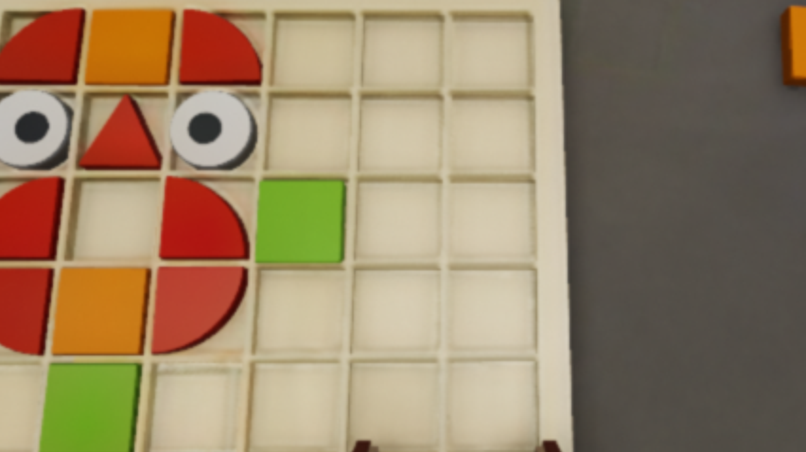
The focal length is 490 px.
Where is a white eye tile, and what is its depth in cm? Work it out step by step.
Location: (195, 140)
Edge pixels: (170, 130), (257, 130)
Size in the image = 257 − 170 = 87 px
Actual size ≈ 2.7 cm
Depth = focal length × actual size / size in the image = 490 × 2.7 / 87 = 15.2 cm
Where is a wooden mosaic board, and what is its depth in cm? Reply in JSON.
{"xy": [472, 212], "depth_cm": 15.5}
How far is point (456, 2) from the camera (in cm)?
16.2
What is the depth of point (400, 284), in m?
0.152
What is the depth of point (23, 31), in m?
0.157
